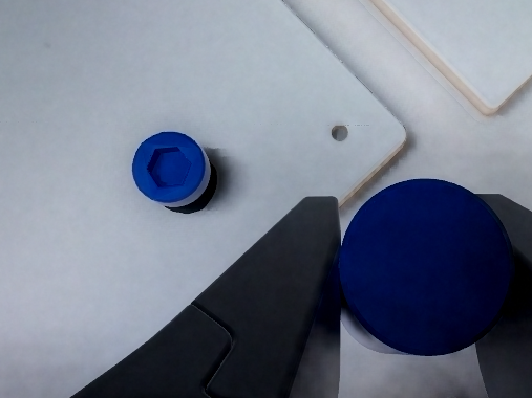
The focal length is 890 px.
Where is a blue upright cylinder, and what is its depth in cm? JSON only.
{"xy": [445, 240], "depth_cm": 8.1}
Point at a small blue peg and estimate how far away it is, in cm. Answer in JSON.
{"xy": [171, 163], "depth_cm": 16.0}
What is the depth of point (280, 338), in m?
0.067
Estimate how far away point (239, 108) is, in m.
0.177
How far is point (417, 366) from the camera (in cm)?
17.7
